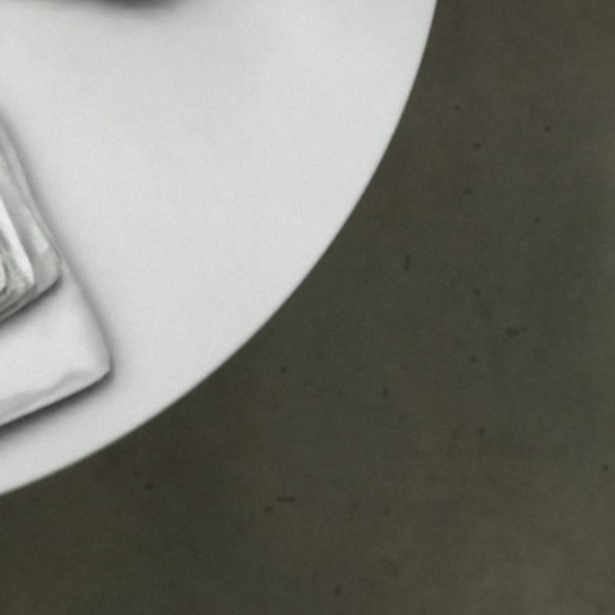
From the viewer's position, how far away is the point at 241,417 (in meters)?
2.402

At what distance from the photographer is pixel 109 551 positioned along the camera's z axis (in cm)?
237.1

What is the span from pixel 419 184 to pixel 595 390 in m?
0.252

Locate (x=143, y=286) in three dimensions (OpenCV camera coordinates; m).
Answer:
(-0.106, -0.013, 1.683)

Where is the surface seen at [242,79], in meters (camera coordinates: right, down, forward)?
(-0.043, -0.149, 1.710)

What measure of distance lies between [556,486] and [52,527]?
46.7 centimetres

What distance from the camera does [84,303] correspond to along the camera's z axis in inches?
65.41

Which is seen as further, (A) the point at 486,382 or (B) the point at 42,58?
(A) the point at 486,382

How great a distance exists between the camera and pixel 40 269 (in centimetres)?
164.8

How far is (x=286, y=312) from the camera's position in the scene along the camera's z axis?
242.0 centimetres

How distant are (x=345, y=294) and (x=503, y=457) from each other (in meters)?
0.210

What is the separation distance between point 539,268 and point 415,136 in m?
0.170

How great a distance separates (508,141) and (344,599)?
1.499ft

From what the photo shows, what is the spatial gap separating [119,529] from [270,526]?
0.454 feet

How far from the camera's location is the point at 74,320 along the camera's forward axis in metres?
1.658

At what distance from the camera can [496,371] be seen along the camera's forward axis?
244.0cm

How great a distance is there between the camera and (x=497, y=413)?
243.5cm

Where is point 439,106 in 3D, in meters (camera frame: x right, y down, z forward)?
(0.124, -0.189, 2.464)

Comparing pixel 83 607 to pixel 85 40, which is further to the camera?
pixel 83 607

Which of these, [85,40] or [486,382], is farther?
[486,382]

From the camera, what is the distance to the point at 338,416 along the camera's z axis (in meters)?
2.414
